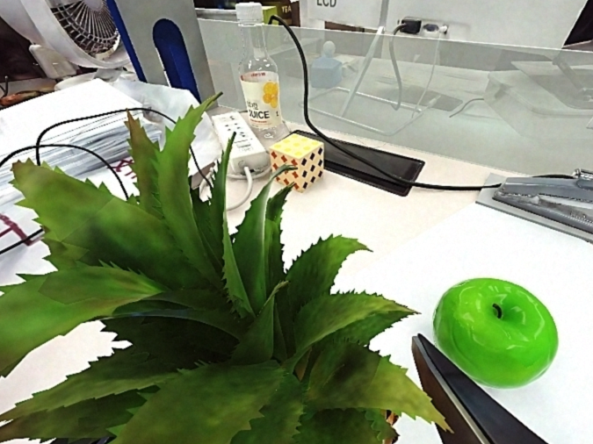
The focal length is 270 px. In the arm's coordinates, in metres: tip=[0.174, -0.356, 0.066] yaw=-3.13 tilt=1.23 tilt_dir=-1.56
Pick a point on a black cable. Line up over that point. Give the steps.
Black cable: at (329, 140)
Going straight down, the gripper lands at: (291, 365)
Error right in the picture ≈ 0.038 m
Error up in the picture ≈ 0.356 m
Picture right, in the arm's axes = (cos(yaw), sin(yaw)) = (cos(-3.13), sin(-3.13)) = (-1.000, -0.012)
Picture up, in the arm's axes = (-sin(yaw), cos(yaw)) = (0.012, -1.000)
Move = error right × picture right + error up × picture up = 0.038 × (-1.000, -0.012) + 0.356 × (0.012, -1.000) = (-0.034, -0.356) m
Target = tip + move = (0.174, -0.356) + (-0.034, -0.356) = (0.140, -0.712) m
Distance to move = √((-0.034)² + (-0.356)²) = 0.358 m
Lined up before the move (within 0.02 m)? 0.358 ≥ 0.02, so no
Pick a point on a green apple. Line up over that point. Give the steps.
Green apple: at (512, 318)
Going straight down, the gripper lands at: (291, 365)
Error right in the picture ≈ 0.149 m
Error up in the picture ≈ 0.048 m
Picture right, in the arm's axes = (cos(yaw), sin(yaw)) = (cos(-3.13), sin(-3.13)) = (-1.000, -0.012)
Picture up, in the arm's axes = (-sin(yaw), cos(yaw)) = (0.012, -1.000)
Move = error right × picture right + error up × picture up = 0.149 × (-1.000, -0.012) + 0.048 × (0.012, -1.000) = (-0.148, -0.050) m
Target = tip + move = (0.174, -0.356) + (-0.148, -0.050) = (0.026, -0.406) m
Distance to move = √((-0.148)² + (-0.050)²) = 0.156 m
Lined up before the move (within 0.02 m)? 0.156 ≥ 0.02, so no
